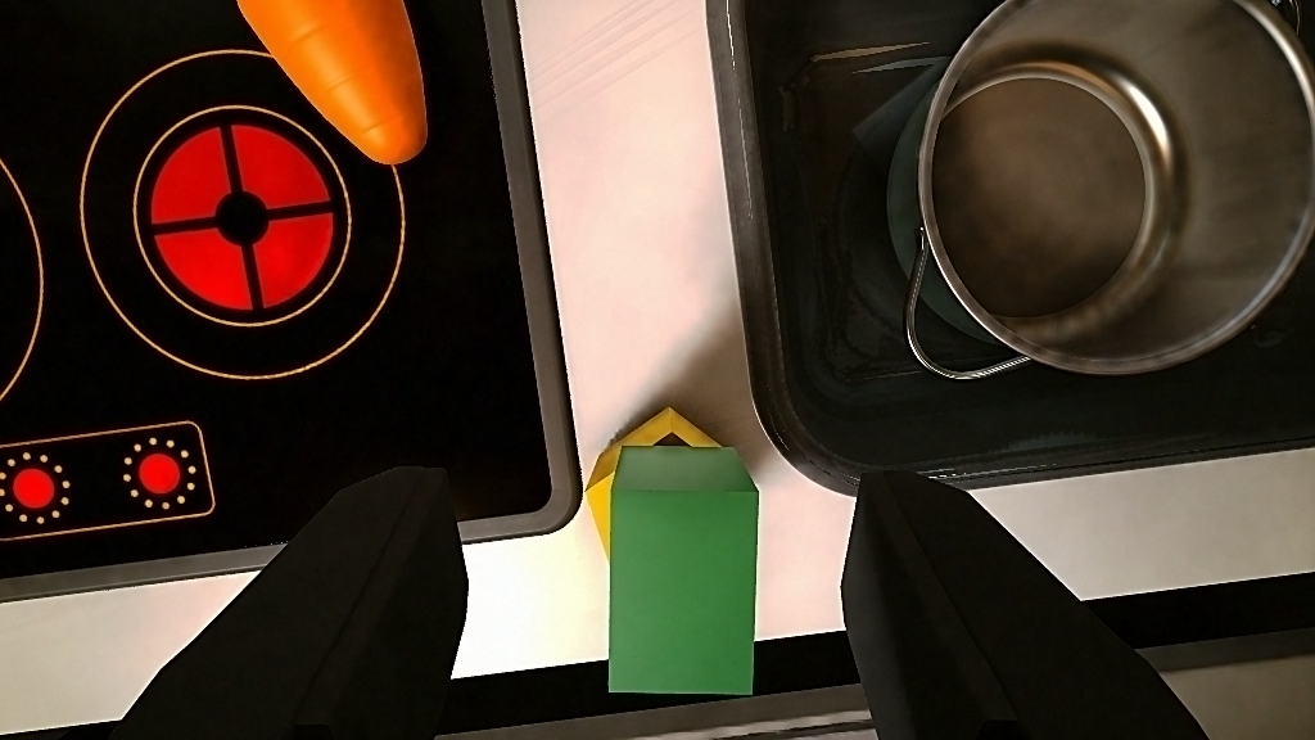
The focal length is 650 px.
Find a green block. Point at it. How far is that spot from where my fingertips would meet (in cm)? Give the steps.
Where the fingertips would meet: pixel (655, 532), depth ≈ 8.7 cm
Green block: pixel (704, 564), depth ≈ 11.6 cm
Ahead = object depth − fingertip depth = 11.6 − 8.7 = 2.9 cm
Right of the fingertips ≈ 0.9 cm
Down from the fingertips ≈ 1.3 cm
Distance = √(ahead² + right² + down²) = √(2.9² + 0.9² + 1.3²) = 3.3 cm
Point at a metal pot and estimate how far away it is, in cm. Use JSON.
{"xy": [1151, 197], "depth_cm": 24.4}
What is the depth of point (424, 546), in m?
0.072
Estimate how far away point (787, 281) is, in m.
0.241
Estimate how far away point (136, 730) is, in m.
0.050
